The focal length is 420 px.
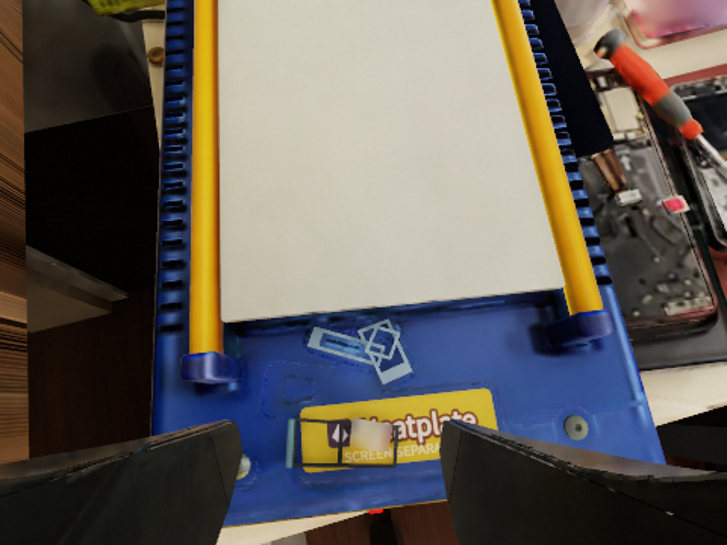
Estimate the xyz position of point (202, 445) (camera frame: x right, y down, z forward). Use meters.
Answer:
(-0.031, 0.033, 0.082)

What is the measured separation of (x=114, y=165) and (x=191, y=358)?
0.601m

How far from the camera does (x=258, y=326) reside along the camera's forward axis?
15.4 centimetres

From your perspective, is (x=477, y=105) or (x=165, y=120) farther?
(x=165, y=120)

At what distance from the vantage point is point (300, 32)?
0.167 m

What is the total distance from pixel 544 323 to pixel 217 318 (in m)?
0.114

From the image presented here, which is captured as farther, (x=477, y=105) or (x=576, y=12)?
(x=576, y=12)

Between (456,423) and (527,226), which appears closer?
(456,423)

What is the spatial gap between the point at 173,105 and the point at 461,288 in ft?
0.472

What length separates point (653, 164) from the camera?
0.806ft

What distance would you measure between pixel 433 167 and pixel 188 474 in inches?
4.66

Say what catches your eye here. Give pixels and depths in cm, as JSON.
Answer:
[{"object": "orange grey screwdriver", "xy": [609, 43], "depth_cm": 25.5}]

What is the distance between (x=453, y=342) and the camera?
0.501ft

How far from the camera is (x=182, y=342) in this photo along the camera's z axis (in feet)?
0.499

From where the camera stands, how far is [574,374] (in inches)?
5.90

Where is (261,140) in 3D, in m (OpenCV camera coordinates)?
(-0.037, -0.048, 0.153)

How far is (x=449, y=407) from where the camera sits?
0.479 feet

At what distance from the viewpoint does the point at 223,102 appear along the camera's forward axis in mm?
157
